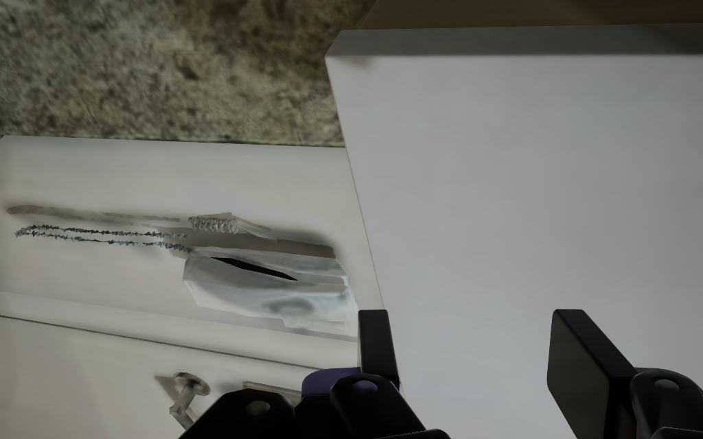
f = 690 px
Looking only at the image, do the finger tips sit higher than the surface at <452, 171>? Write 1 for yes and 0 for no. 0
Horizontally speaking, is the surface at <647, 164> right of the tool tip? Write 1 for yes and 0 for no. 1
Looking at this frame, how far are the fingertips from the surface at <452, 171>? 8.3 centimetres
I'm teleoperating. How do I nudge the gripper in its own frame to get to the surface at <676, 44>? right by 6.1 centimetres, up by 7.1 centimetres and forward by 3.7 centimetres
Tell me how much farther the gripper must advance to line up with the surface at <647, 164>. 5.1 centimetres
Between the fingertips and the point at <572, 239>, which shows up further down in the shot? the fingertips
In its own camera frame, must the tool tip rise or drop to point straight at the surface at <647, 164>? up
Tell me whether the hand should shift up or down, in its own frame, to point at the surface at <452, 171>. up
